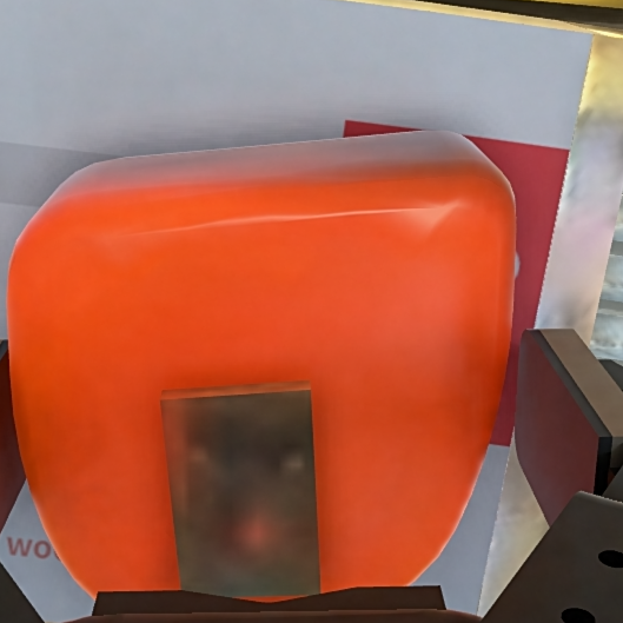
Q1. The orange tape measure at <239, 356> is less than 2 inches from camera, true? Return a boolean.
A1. false

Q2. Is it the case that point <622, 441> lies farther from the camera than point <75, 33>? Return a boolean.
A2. false

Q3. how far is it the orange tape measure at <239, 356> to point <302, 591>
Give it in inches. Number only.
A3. 1.4

